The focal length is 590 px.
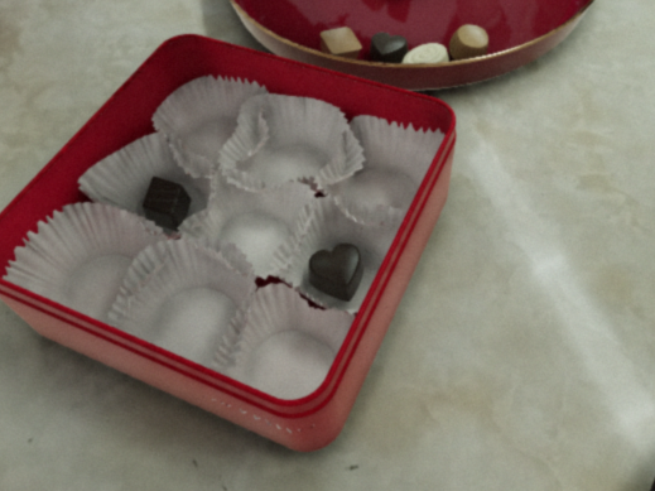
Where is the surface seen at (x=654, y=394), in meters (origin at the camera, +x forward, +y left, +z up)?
(0.273, -0.156, -0.071)

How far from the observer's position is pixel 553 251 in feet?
1.056

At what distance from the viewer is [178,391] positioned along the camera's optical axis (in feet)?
0.912

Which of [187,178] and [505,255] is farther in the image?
[187,178]

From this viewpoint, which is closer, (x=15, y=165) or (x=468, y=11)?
(x=15, y=165)

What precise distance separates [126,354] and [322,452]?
0.099 m

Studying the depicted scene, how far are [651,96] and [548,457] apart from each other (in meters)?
0.259

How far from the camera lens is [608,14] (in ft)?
1.427

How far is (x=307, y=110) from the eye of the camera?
36.0 cm

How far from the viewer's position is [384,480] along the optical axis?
262mm

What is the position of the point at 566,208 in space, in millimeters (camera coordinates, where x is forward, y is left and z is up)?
(338, -140, 21)

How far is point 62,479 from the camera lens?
0.902 feet

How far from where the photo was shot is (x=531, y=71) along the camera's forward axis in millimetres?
406

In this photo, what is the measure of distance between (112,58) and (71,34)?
1.97 inches

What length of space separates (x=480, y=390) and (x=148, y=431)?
0.161 metres

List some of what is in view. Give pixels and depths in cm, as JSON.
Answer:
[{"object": "red box", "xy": [186, 376], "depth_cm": 24.5}]

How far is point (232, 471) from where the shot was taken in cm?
27.0

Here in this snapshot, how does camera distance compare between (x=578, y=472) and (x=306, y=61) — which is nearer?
(x=578, y=472)
